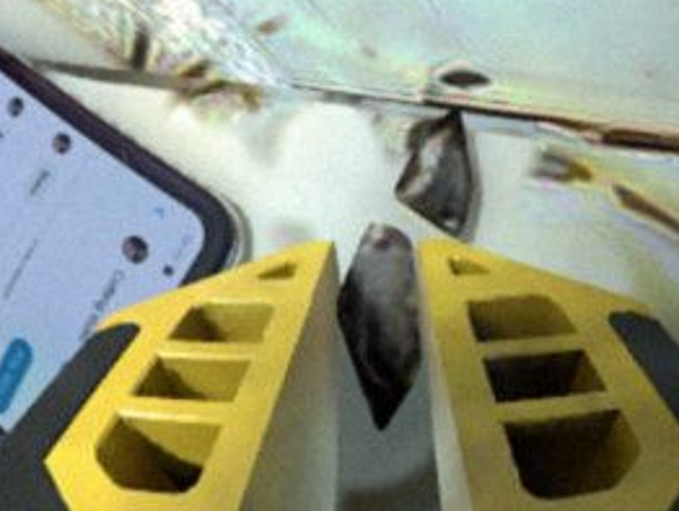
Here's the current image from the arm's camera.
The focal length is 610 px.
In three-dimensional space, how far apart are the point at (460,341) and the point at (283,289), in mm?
25
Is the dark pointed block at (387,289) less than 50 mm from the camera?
no
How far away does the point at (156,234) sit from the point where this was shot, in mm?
127
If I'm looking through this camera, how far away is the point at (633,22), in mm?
76
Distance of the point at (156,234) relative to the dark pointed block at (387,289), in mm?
57
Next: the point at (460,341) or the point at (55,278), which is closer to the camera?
point at (460,341)
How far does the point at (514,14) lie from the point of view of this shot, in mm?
82
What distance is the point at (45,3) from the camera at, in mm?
101
